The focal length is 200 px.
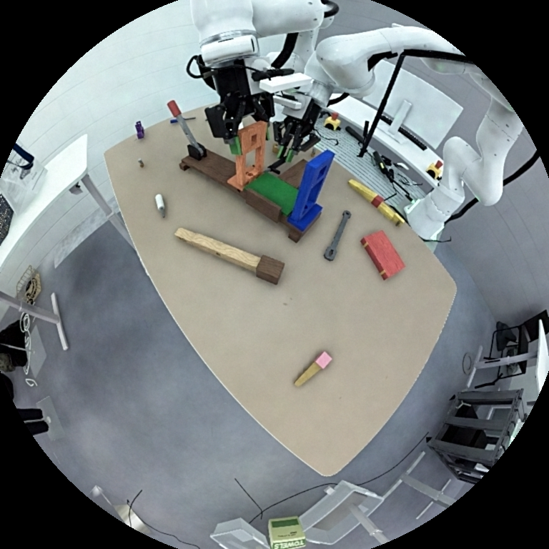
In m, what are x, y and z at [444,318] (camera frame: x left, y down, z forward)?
(-0.439, 0.113, 0.376)

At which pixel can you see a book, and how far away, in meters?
[377,246], 0.403 meters

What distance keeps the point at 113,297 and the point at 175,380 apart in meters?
0.763

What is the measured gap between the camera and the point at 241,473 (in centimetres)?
80.5

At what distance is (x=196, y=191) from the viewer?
42.9 centimetres

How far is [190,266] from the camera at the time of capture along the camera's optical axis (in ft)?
1.167

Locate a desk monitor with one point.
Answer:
[428, 124]

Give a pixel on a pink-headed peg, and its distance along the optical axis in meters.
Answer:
(318, 364), 0.303 meters

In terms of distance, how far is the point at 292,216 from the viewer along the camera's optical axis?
0.366 m

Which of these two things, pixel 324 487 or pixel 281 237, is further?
pixel 324 487

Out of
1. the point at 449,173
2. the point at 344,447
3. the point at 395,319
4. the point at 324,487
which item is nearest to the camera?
the point at 344,447

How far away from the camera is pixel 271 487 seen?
0.771 metres

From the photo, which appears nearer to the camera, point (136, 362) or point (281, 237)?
point (281, 237)

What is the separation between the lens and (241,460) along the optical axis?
0.849 meters

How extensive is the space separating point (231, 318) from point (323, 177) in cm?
29.0

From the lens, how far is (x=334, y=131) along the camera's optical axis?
893 millimetres

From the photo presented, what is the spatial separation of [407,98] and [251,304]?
1326 millimetres

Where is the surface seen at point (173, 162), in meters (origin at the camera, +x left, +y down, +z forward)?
(0.294, -0.325, 0.468)

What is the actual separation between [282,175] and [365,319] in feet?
1.151

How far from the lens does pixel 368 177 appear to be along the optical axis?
74.4 cm
